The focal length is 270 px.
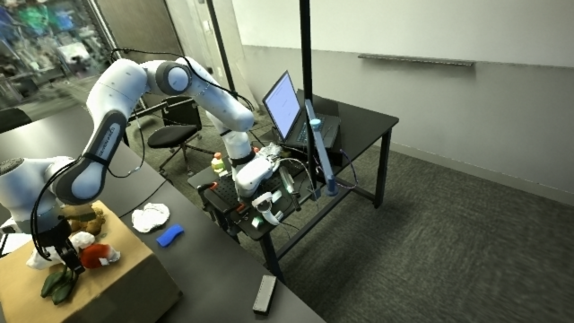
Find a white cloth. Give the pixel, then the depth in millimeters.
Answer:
[157,214], 1320 millimeters

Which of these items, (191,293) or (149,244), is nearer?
(191,293)

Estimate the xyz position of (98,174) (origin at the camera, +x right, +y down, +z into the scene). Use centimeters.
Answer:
(-47.8, 3.3, 67.2)

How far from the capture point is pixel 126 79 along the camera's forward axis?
74.2 cm

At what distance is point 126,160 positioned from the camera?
74.53 inches

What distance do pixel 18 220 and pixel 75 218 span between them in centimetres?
10.9

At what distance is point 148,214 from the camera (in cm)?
131.1

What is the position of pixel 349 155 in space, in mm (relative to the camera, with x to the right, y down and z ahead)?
(339, -32, 1443)

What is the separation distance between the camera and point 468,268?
64.47 inches

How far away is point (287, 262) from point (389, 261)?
685mm

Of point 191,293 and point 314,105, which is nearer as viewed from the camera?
point 191,293

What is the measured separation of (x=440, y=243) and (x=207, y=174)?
5.241 feet

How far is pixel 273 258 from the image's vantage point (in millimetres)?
1248

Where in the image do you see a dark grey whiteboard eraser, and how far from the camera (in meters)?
(267, 285), 0.931 meters

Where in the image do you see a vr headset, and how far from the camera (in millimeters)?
(259, 174), 1073 millimeters

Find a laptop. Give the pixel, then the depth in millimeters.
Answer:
(288, 109), 1513 millimeters

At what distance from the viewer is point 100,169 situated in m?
0.677

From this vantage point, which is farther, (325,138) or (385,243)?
(385,243)

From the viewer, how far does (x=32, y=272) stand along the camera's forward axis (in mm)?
838

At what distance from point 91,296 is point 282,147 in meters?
1.011

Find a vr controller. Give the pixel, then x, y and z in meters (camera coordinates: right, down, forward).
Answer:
(265, 204), at (-0.086, 0.174, 1.082)

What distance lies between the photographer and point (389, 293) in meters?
1.586

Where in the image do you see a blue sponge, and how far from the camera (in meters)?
(170, 236), 1.199 meters
